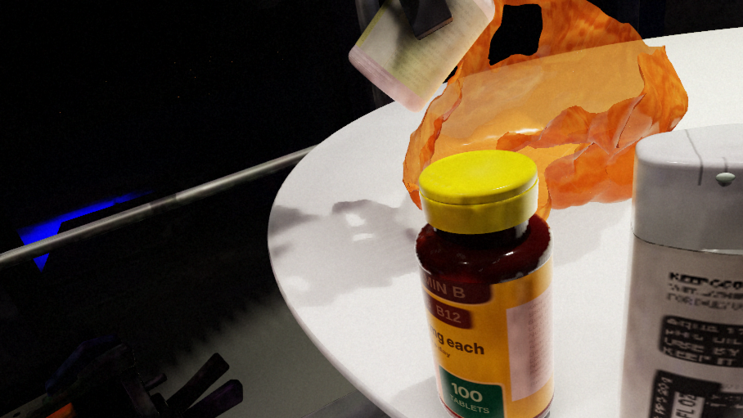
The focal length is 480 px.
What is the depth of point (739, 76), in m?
0.542
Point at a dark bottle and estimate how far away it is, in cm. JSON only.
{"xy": [461, 274], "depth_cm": 15.8}
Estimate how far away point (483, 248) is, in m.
0.160
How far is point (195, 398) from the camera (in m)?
0.507
